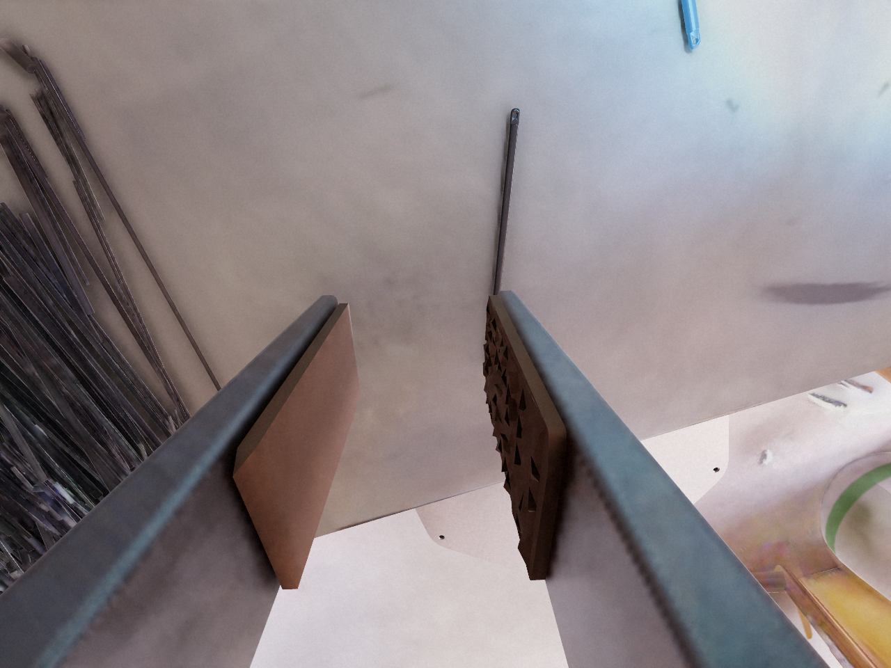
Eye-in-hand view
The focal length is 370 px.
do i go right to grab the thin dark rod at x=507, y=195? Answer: yes
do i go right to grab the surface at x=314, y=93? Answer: no
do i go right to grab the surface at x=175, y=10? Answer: no
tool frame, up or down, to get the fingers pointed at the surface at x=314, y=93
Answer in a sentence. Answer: In gripper coordinates, the vertical direction toward the surface at x=314, y=93 is up.
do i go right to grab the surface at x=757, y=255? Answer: yes
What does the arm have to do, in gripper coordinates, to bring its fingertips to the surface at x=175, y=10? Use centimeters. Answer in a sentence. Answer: Using the gripper's own axes, the move from the fingertips to the surface at x=175, y=10 is 7.5 cm to the left, 8.3 cm up and 6.7 cm forward.
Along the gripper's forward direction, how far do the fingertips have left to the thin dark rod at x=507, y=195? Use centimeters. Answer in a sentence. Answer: The remaining forward travel before the fingers are even with the thin dark rod at x=507, y=195 is 6.3 cm.
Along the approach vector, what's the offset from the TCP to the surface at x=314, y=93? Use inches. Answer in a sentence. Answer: For the fingertips to be even with the surface at x=314, y=93, the arm must advance 2.6 in.
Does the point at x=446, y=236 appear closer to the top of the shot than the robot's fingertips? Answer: Yes.
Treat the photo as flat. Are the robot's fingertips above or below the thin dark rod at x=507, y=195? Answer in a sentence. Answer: In the photo, the robot's fingertips are below the thin dark rod at x=507, y=195.
